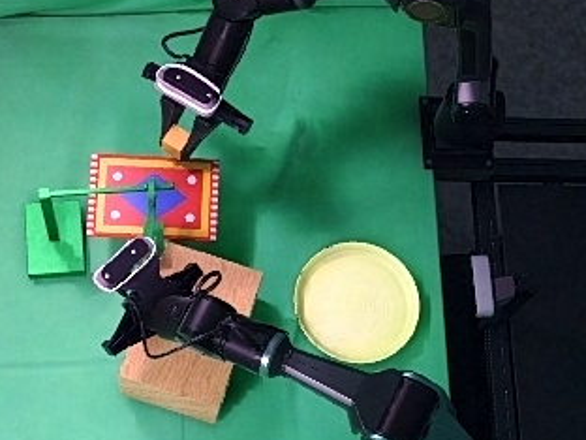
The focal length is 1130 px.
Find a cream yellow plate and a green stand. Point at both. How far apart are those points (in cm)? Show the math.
Cream yellow plate: at (382, 301), depth ≈ 167.2 cm
Green stand: at (53, 258), depth ≈ 161.6 cm
Offset in the image plane ≈ 47.8 cm
Depth offset = 167.2 - 161.6 = 5.6 cm
Total distance = √(offset in the image plane² + depth offset²) = √(47.8² + 5.6²) = 48.1 cm
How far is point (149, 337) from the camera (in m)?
1.445
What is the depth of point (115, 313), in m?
1.625
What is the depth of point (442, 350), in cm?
166.4
